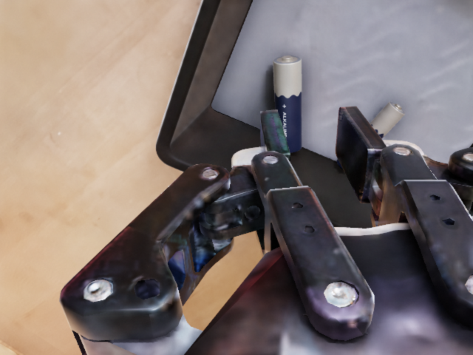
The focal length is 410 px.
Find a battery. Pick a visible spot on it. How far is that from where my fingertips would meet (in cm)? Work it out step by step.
Where the fingertips would meet: pixel (307, 130), depth ≈ 16.8 cm
Battery: pixel (388, 112), depth ≈ 21.1 cm
Ahead = object depth − fingertip depth = 21.1 − 16.8 = 4.3 cm
Right of the fingertips ≈ 4.9 cm
Down from the fingertips ≈ -1.4 cm
Distance = √(ahead² + right² + down²) = √(4.3² + 4.9² + (-1.4)²) = 6.7 cm
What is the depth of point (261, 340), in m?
0.07
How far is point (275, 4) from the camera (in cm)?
19.8
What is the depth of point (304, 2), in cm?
19.6
